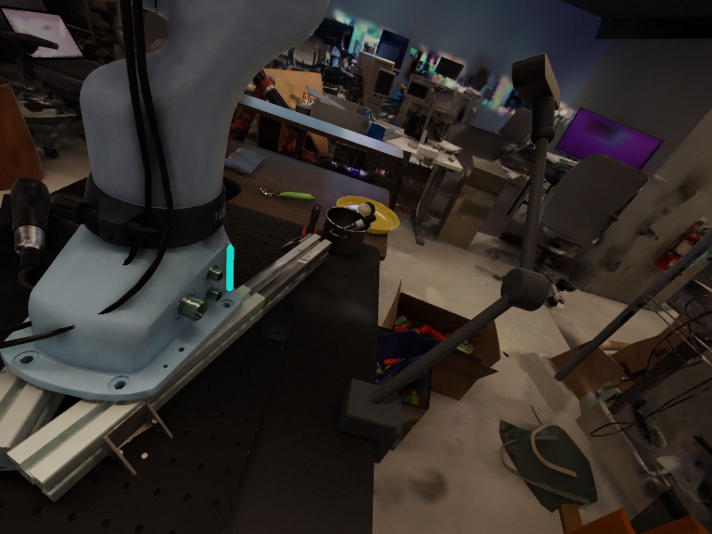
Identify the one closer to the camera: the spot at [14, 298] or the spot at [383, 85]. Answer: the spot at [14, 298]
depth from camera for the blue towel seen at [244, 162] Answer: 94 cm
From the camera, how far is the spot at [131, 384]? Answer: 29 cm
From the camera, how far is the spot at [225, 457]? Answer: 31 cm
